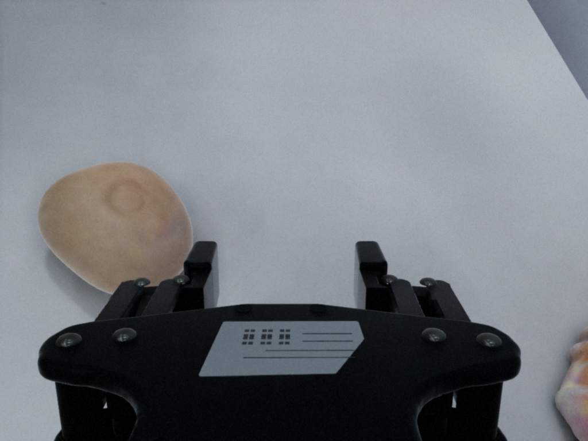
(1) distance from camera to the surface at (134,233) in centimeters? Just the number.
Solution: 23.7
(2) distance from camera to the surface at (57,108) in centimeters? Just the number.
Solution: 32.1
(3) distance from camera to the surface at (404,173) in centimeters? Just the number.
Solution: 35.9
(4) distance from camera to the surface at (546,440) in centimeters? Just the number.
Solution: 28.4
(5) distance from camera to the surface at (316,223) in centimeters? Just the number.
Solution: 32.2
(6) distance from camera to the surface at (209,34) in centimeters? Just the number.
Solution: 38.4
(7) Depth of the surface at (196,139) from the viewer in centimeters? Just the number.
Solution: 33.3
